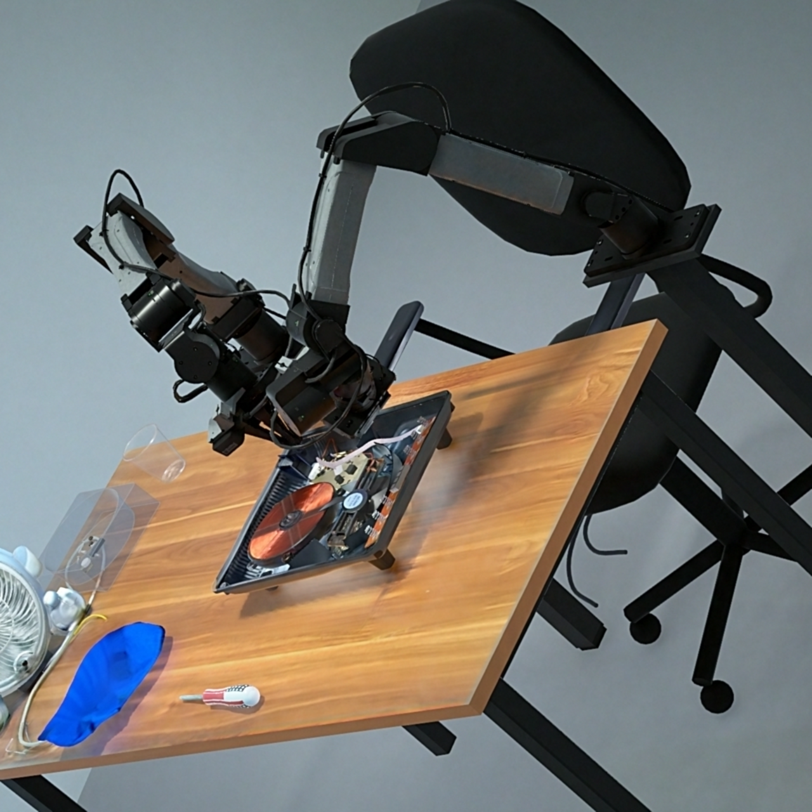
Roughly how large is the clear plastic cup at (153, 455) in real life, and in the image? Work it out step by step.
Actual size ≈ 9.4 cm
Edge pixels: (133, 435), (176, 478)
Size in pixels = √((176 - 133)² + (478 - 435)²) = 61 px
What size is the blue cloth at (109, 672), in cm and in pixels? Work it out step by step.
Actual size ≈ 20.9 cm
Edge pixels: (56, 745), (147, 622)
Size in pixels = √((147 - 56)² + (745 - 622)²) = 153 px
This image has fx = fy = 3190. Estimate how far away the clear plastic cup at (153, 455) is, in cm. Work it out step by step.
Distance = focal length × actual size / size in pixels = 3190 × 9.4 / 61 = 491.6 cm
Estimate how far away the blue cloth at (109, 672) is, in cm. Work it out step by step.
Distance = focal length × actual size / size in pixels = 3190 × 20.9 / 153 = 435.8 cm
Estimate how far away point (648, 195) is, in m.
4.584
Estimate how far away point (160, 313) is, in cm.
418.9
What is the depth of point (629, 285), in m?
4.298
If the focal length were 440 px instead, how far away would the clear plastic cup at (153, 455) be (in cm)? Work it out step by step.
Distance = focal length × actual size / size in pixels = 440 × 9.4 / 61 = 67.8 cm
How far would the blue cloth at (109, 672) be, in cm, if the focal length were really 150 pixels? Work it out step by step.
Distance = focal length × actual size / size in pixels = 150 × 20.9 / 153 = 20.5 cm
